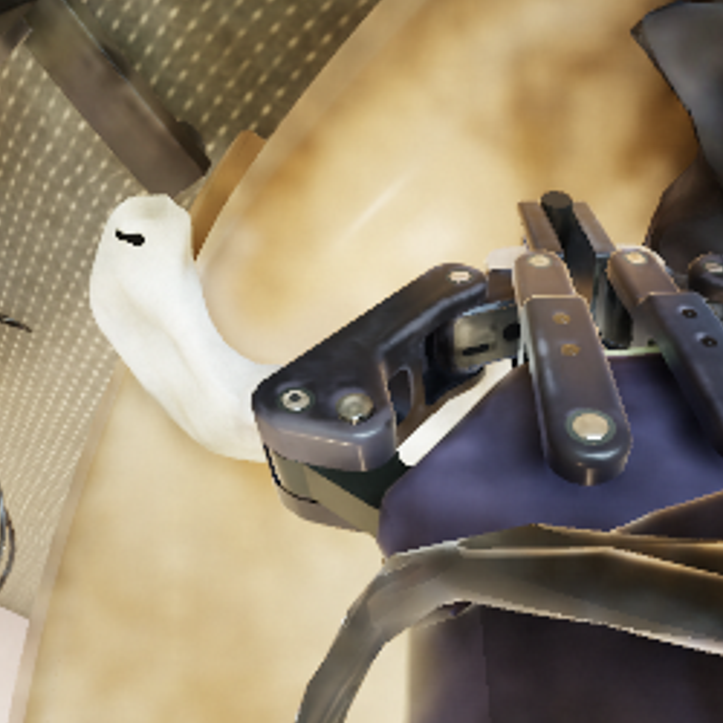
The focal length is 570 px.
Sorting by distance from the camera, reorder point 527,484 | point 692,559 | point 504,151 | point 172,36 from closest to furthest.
point 692,559
point 527,484
point 504,151
point 172,36

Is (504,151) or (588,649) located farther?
(504,151)

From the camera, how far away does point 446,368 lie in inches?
5.08

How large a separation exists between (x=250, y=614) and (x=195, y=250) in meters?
0.236

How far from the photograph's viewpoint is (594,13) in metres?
0.133

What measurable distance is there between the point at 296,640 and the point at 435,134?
9.29 inches

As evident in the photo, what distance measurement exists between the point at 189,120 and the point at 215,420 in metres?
0.451

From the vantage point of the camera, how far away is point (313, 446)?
0.290 ft

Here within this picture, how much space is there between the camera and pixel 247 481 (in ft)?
0.987

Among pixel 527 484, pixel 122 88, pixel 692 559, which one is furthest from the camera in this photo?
pixel 122 88

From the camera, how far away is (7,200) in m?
0.659

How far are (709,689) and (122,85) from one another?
570mm

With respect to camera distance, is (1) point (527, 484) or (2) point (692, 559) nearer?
(2) point (692, 559)

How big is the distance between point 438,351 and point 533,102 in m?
0.088

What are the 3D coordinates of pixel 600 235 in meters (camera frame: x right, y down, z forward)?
(0.060, -0.030, 0.132)

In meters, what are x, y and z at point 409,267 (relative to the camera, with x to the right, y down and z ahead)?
(0.017, -0.034, 0.205)

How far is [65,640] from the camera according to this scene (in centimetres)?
19.5

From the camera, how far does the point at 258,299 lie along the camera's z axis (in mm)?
229

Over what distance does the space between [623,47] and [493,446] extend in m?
0.134

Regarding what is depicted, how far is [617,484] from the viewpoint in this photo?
0.072 m

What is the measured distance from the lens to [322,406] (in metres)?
0.091

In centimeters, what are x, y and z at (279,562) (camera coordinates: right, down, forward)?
(-4.4, 10.4, 28.3)

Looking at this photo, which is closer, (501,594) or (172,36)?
(501,594)
